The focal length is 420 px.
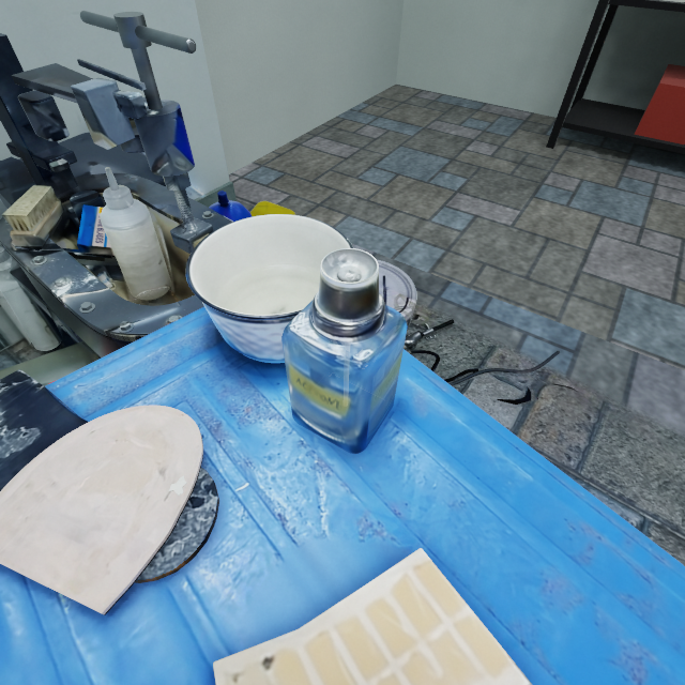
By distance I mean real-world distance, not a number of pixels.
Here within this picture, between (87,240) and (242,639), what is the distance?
1.876 ft

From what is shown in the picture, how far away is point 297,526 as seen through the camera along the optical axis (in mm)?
235

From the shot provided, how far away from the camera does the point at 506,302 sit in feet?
3.64

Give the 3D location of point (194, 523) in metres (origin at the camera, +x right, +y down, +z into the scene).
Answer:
(-0.081, 0.099, 0.228)

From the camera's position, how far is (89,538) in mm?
217

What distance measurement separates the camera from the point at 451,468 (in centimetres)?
26.0

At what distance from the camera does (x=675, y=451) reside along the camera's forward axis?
818mm

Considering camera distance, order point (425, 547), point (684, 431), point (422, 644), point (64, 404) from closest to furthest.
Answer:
point (422, 644), point (425, 547), point (64, 404), point (684, 431)

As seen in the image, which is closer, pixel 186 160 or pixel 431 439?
pixel 431 439

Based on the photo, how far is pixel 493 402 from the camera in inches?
35.03

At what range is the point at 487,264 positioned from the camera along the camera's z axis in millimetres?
1219

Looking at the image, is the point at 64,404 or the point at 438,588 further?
the point at 64,404

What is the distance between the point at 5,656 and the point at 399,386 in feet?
0.83

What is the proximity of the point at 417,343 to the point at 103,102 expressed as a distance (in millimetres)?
786

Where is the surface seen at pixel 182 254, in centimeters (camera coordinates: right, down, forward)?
(-25.5, -14.1, 66.6)

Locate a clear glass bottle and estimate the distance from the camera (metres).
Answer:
(362, 380), 0.206 metres

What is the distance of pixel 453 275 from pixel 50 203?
0.94 metres

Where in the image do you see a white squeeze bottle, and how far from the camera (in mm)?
(131,240), 543 mm

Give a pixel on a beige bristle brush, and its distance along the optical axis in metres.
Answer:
(43, 213), 0.574 metres

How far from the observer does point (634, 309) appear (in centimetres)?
109.4
